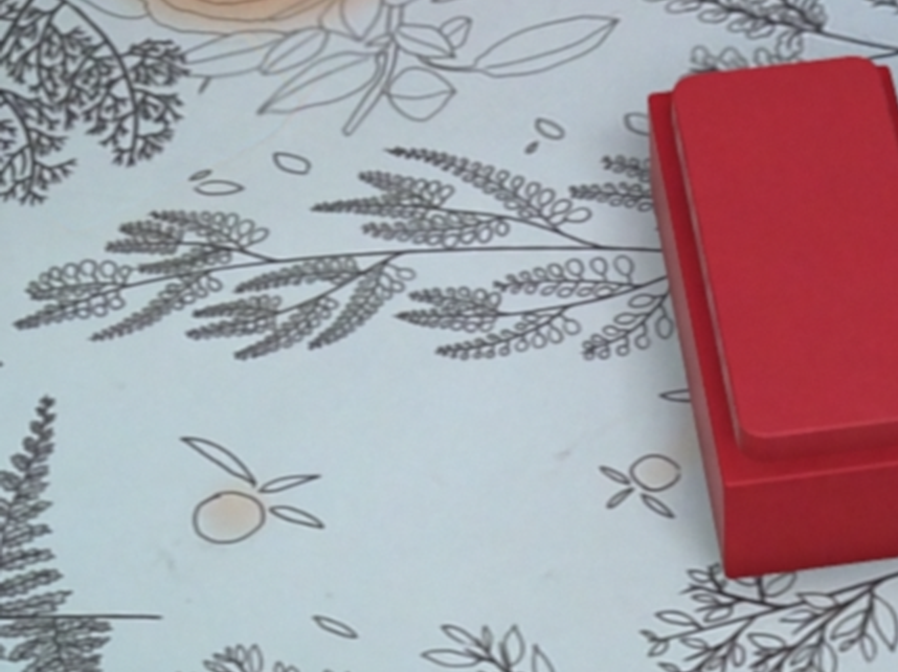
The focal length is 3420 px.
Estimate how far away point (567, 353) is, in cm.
43.5
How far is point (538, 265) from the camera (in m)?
0.445
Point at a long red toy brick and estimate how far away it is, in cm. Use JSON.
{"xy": [837, 301], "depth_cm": 40.8}
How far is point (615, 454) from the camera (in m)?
0.424
